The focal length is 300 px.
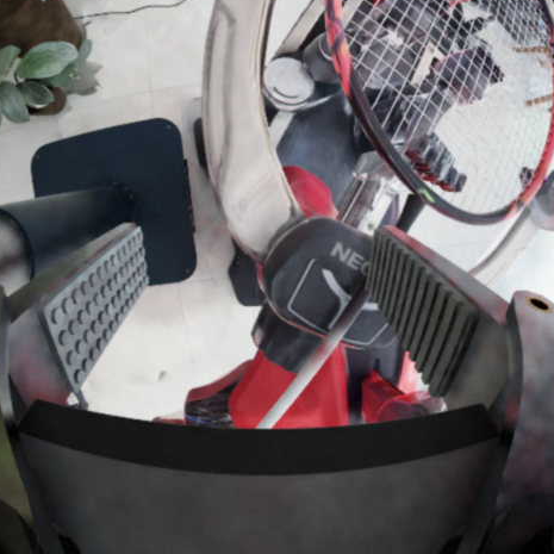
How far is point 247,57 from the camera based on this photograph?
0.368ft

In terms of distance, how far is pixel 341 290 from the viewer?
154mm

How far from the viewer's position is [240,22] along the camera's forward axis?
0.343ft

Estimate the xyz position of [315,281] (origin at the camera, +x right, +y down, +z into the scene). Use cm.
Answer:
(1.9, 0.2, 14.8)

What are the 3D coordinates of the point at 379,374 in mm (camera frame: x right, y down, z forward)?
(140, 131, 383)

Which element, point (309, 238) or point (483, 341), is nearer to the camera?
point (483, 341)

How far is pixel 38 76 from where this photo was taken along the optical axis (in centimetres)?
53.1

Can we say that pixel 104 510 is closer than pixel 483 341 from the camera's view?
Yes

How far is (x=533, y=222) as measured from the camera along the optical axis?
0.18m

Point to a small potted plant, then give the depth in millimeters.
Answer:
[36,88], 622 millimeters

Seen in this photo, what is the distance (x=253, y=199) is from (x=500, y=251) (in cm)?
18.3

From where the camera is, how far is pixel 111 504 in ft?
0.05

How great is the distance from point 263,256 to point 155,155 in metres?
0.82

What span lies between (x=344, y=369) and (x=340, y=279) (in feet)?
0.84

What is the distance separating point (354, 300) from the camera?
147 millimetres

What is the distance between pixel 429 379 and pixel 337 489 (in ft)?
0.16

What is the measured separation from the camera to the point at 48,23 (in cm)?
50.6

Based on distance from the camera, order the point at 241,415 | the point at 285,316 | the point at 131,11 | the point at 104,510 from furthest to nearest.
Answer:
the point at 131,11 → the point at 241,415 → the point at 285,316 → the point at 104,510
